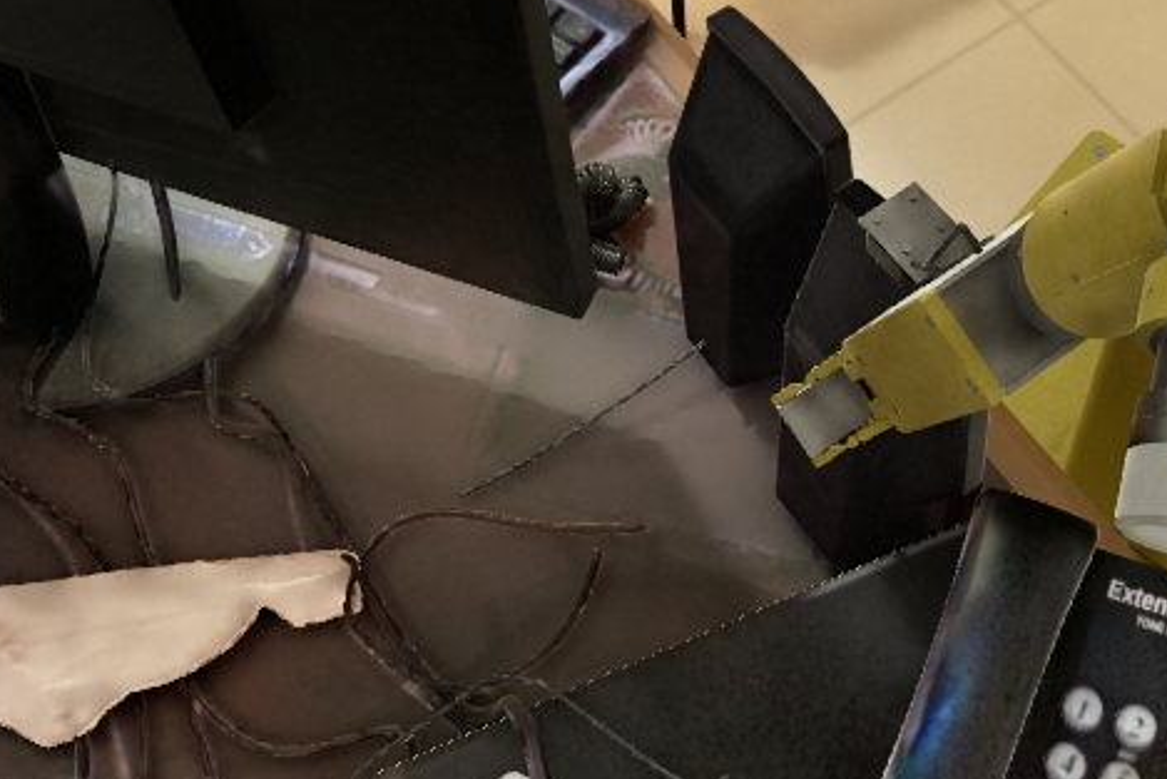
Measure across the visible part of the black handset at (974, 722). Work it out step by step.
Physical size: about 4.2 cm
Opposite edges: (913, 700), (1017, 738)
Size in pixels = sqrt((1017 - 913)^2 + (738 - 700)^2) = 111 px
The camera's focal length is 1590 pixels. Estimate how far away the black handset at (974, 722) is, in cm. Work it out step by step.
Distance from the camera = focal length * physical size / size in pixels = 1590 * 4.2 / 111 = 60.2 cm
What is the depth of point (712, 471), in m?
0.836
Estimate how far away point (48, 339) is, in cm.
87.2
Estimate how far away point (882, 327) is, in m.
0.524
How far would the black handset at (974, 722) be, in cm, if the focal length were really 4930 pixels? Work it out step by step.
Distance from the camera = focal length * physical size / size in pixels = 4930 * 4.2 / 111 = 186.5 cm
